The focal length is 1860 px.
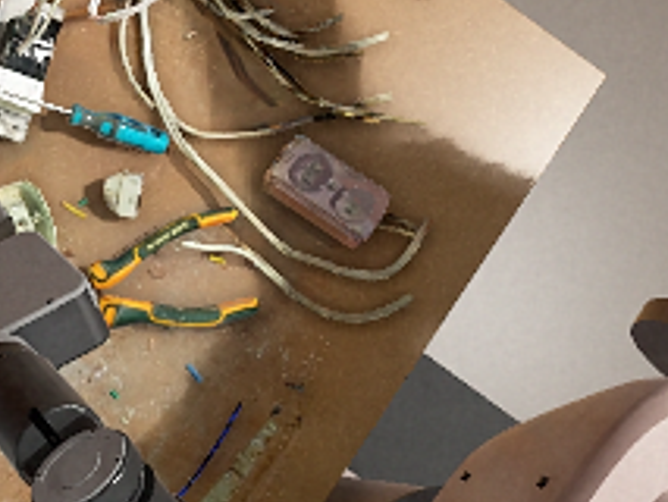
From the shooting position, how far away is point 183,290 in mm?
1429

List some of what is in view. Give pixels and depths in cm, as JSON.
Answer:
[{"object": "green orange cutters", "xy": [127, 261], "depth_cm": 140.0}]

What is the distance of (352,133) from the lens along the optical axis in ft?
4.82

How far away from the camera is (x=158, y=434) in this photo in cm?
141.5

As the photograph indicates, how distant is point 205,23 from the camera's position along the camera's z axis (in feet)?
4.77

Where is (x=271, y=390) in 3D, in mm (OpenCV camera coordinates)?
(-49, 108, 1435)

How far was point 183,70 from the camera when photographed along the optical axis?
4.744ft

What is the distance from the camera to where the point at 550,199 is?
2295mm

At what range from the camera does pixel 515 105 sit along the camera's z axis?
1497 mm

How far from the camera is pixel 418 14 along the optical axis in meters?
1.49
